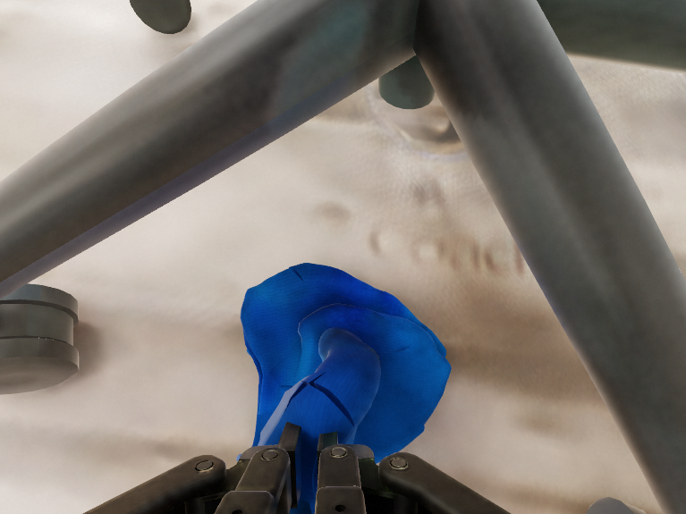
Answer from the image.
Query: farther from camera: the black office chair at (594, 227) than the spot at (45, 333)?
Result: Nope
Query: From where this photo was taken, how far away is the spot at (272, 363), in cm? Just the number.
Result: 19.3
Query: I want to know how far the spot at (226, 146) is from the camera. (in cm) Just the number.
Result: 18.0
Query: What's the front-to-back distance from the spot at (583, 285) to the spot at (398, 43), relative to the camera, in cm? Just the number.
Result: 6.3
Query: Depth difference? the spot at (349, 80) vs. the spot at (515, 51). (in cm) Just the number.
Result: 3.9
